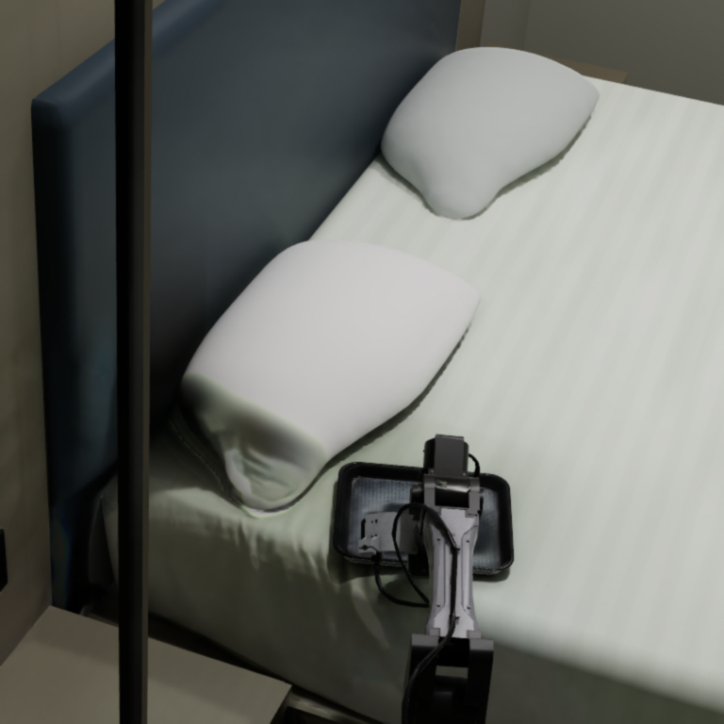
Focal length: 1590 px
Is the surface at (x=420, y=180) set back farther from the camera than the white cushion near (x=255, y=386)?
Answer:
Yes
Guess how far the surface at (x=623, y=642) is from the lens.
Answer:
2.09 meters
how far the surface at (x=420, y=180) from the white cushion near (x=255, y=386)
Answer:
0.87 meters
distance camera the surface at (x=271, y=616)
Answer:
2.25 meters
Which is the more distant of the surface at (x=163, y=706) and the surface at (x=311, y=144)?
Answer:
The surface at (x=311, y=144)
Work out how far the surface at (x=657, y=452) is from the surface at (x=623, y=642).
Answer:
0.44 meters
